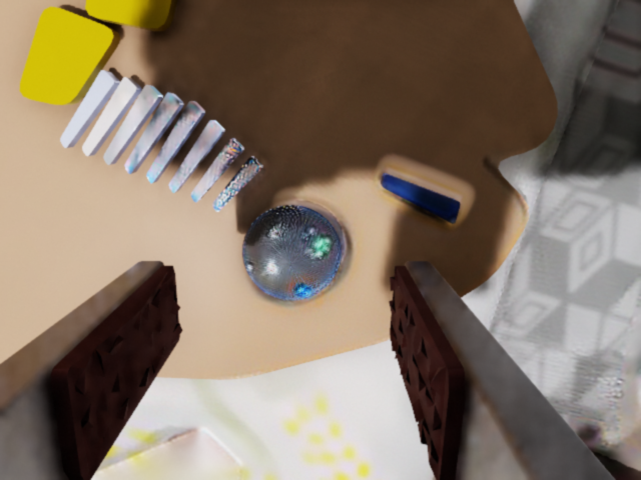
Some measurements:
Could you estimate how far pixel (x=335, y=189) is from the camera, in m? Roughly 0.127 meters from the viewpoint.
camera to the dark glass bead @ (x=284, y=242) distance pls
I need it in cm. That's 12.0 centimeters.
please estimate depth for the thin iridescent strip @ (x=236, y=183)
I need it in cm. About 12.3 centimeters from the camera.
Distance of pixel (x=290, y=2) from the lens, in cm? About 11.4 centimeters from the camera.
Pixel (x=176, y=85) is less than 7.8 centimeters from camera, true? No.
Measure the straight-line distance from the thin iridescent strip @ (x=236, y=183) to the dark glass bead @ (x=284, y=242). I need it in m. approx 0.022 meters
